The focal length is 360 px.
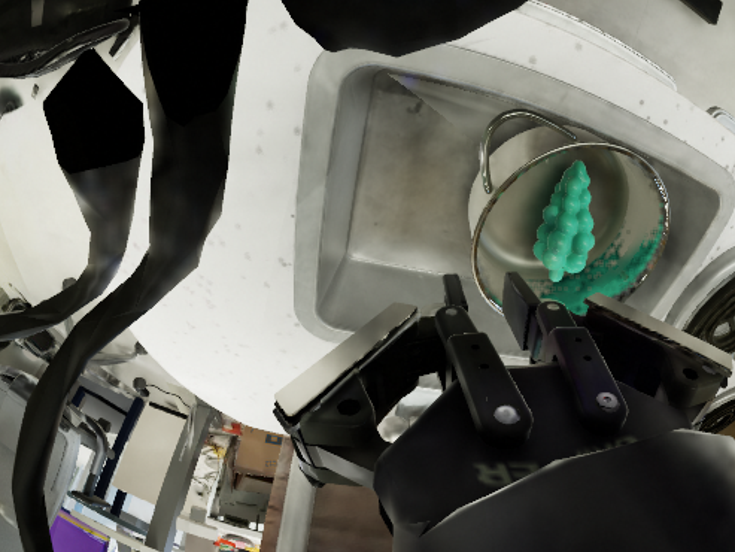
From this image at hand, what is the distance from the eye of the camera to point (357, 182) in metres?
0.231

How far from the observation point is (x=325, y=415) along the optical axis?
79mm

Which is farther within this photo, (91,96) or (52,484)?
(52,484)

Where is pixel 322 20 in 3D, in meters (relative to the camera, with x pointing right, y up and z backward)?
(-0.003, 0.015, -0.017)

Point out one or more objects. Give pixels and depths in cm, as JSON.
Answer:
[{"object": "teal toy", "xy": [570, 226], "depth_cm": 19.3}]

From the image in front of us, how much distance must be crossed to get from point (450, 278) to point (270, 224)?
3.85 inches

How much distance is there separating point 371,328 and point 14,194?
5.320 ft

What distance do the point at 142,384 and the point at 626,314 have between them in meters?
1.909

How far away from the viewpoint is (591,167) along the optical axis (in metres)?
0.201

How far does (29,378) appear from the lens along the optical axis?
79.8 centimetres

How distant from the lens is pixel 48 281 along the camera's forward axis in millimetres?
1152

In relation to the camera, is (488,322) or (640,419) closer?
(640,419)

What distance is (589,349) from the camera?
84 mm

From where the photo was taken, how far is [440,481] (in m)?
0.061

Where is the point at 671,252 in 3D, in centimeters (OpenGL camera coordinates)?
(20.2, 1.6, -17.5)

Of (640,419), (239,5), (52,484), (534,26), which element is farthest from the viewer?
(52,484)

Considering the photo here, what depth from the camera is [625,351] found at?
9.9 centimetres

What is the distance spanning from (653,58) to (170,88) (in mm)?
881
